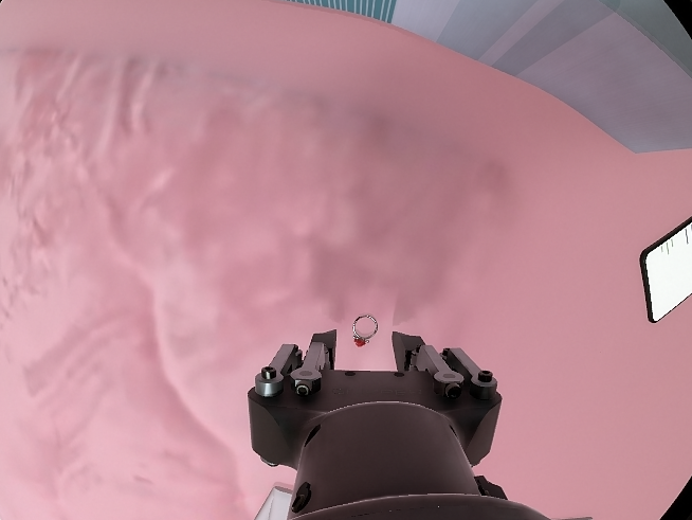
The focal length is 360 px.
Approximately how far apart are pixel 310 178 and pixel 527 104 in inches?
6.53

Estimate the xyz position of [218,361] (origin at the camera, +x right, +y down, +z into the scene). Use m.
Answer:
(-0.099, 0.080, 0.258)

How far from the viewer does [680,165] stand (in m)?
0.22

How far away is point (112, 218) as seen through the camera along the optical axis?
0.23 m

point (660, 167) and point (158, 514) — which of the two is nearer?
point (660, 167)

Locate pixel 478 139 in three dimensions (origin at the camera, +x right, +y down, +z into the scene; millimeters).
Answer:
(92, -83, 223)

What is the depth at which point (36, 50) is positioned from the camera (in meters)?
0.20

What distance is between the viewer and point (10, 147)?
0.22m

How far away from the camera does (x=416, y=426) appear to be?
0.259ft

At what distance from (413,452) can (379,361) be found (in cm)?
19.0

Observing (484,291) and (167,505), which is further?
(167,505)

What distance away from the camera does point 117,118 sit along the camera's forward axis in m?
0.22

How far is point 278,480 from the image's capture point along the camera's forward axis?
0.28m

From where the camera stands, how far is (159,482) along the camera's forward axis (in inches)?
11.21

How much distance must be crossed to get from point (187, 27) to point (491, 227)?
268 millimetres

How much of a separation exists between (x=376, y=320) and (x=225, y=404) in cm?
14.3

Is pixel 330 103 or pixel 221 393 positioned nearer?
pixel 330 103
